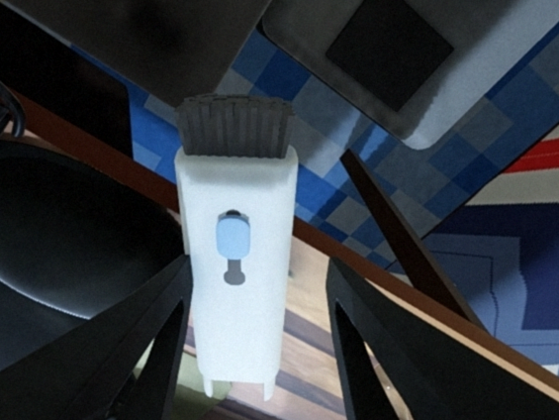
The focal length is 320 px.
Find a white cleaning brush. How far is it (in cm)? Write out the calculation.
Position in the image: (223, 244)
Edges: (184, 248), (290, 246)
Size in the image = sqrt((290 - 184)^2 + (248 - 246)^2) = 106 px
Actual size ≈ 3.7 cm
Distance from the camera = focal length * actual size / size in the image = 320 * 3.7 / 106 = 11.2 cm
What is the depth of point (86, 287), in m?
0.119
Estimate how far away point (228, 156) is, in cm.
9.5
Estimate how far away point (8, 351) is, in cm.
16.8
